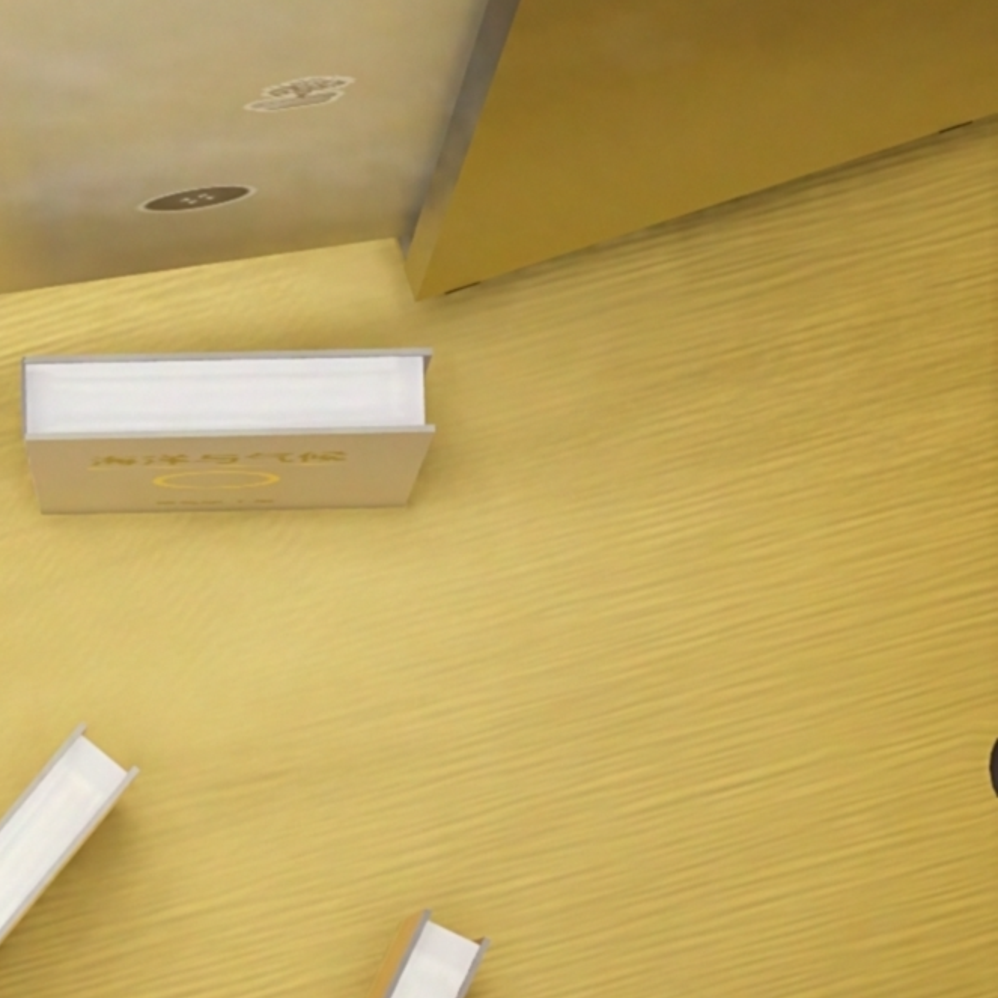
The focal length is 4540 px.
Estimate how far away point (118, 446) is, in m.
1.869
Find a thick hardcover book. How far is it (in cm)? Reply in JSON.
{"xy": [182, 414], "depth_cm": 185.1}
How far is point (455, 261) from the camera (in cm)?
190.4
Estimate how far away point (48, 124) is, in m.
1.612
